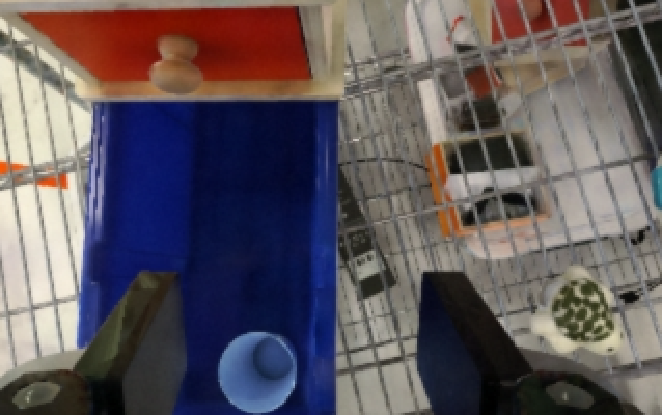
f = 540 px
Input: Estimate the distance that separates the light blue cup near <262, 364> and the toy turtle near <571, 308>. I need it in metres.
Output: Straight-line distance, the light blue cup near <262, 364> to the toy turtle near <571, 308>: 0.222 m.
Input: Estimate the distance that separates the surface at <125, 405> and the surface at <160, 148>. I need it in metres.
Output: Straight-line distance, the surface at <125, 405> to the surface at <160, 148>: 0.324 m.
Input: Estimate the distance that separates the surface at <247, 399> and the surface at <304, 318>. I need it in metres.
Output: Straight-line distance, the surface at <247, 399> to the surface at <304, 318>: 0.080 m.
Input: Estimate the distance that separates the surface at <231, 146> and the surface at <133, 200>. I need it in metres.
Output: Straight-line distance, the surface at <231, 146> to the surface at <133, 200>: 0.116 m.
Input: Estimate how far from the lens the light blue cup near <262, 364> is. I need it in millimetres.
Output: The light blue cup near <262, 364> appears at a camera distance of 402 mm.
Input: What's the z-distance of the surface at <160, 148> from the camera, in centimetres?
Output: Seen from the camera, the surface at <160, 148> lies at a depth of 37.2 cm.
